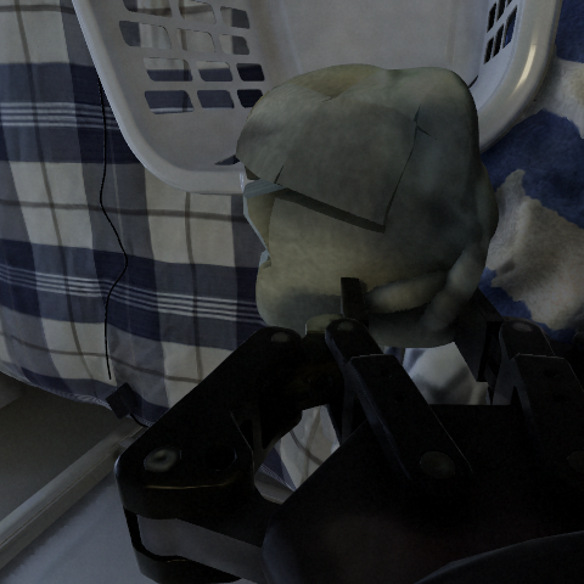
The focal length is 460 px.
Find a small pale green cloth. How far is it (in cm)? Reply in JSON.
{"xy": [399, 135], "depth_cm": 14.5}
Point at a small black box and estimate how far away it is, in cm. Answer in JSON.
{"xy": [119, 406], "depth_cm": 97.7}
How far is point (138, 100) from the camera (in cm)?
45.6
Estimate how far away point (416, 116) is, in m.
0.142
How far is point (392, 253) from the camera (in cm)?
16.1
